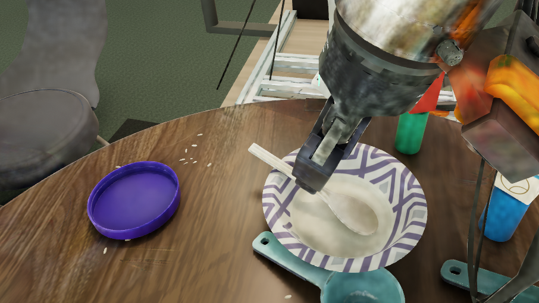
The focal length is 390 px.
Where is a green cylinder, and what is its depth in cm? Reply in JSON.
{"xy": [407, 133], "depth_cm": 43.4}
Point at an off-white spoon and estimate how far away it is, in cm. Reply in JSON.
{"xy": [354, 212], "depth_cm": 38.7}
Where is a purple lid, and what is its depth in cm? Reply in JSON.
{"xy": [110, 205], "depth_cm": 41.8}
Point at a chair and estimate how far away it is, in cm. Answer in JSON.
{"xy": [18, 110], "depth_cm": 159.6}
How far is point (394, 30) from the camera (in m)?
0.20
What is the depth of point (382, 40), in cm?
21.1
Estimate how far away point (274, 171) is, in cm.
40.0
